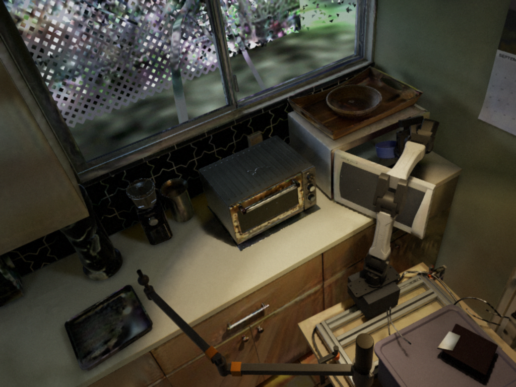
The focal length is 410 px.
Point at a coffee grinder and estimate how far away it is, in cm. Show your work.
Pixel: (144, 190)
Endpoints: (137, 179), (161, 242)
Size in the image = √((161 - 137)² + (242 - 179)²) = 67 px
Actual size ≈ 30.1 cm
Depth = focal length · actual size / size in the image = 410 · 30.1 / 67 = 184.2 cm
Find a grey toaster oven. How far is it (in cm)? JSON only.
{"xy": [270, 177], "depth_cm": 170.7}
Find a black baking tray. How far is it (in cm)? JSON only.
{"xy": [93, 338], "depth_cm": 153.5}
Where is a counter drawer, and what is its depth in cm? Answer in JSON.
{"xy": [268, 300], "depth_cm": 173.4}
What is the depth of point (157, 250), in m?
1.830
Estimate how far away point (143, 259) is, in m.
1.798
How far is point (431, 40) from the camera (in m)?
1.809
